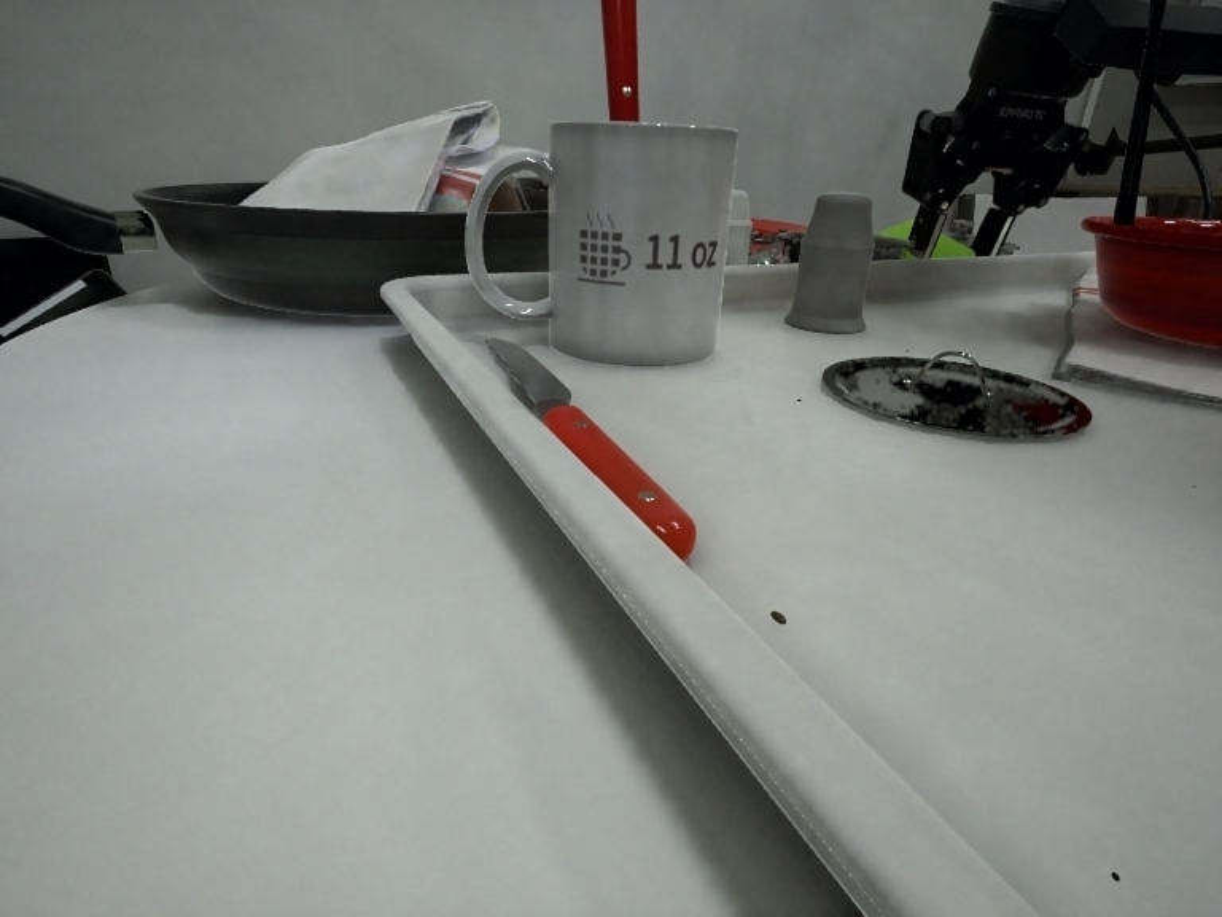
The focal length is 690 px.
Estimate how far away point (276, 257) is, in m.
0.36
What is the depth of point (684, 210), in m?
0.28
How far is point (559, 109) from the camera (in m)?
0.89
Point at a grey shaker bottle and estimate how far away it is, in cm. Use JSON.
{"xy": [844, 244], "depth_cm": 36.0}
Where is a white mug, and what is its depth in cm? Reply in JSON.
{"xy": [646, 284], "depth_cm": 28.8}
